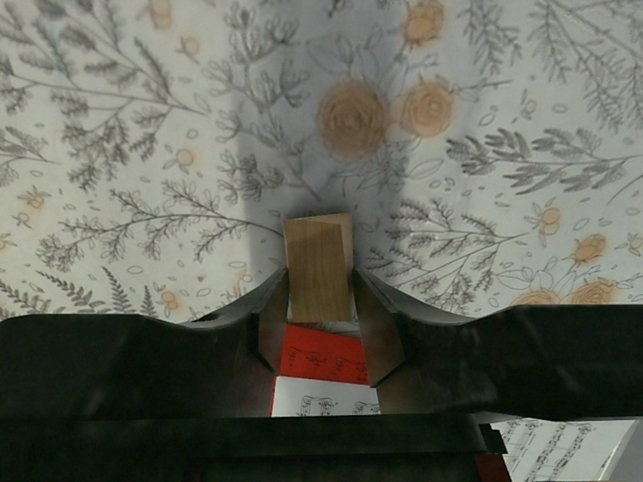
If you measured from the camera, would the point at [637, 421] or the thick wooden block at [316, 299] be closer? The thick wooden block at [316, 299]
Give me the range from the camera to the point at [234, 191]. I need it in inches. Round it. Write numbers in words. Six inches
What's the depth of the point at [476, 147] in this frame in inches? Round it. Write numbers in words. Five inches
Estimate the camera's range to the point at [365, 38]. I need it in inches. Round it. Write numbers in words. Five inches
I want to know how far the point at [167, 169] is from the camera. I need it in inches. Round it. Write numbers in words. Five inches
